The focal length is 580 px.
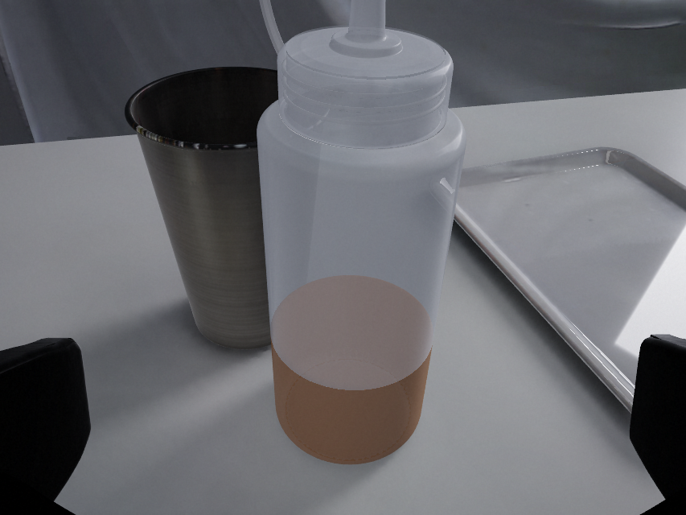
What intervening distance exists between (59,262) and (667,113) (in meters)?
0.56

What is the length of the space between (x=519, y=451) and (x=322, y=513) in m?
0.09

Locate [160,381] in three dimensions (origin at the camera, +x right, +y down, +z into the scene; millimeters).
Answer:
(-90, 61, 290)

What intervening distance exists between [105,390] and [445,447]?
6.43 inches

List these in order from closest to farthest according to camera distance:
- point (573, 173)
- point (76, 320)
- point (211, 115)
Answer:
point (211, 115) < point (76, 320) < point (573, 173)

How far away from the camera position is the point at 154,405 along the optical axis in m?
0.28

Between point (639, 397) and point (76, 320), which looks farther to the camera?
point (76, 320)

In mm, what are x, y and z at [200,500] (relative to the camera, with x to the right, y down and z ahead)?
(-58, 99, 241)

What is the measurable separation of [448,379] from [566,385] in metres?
0.06

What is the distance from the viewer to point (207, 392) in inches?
11.21

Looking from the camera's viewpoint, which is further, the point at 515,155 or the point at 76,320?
the point at 515,155

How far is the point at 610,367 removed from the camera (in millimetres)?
293

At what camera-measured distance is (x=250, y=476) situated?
249mm

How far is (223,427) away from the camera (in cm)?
26.9

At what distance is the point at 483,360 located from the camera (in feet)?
1.00

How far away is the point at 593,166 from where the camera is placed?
47.3 cm

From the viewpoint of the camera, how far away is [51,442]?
0.10 metres
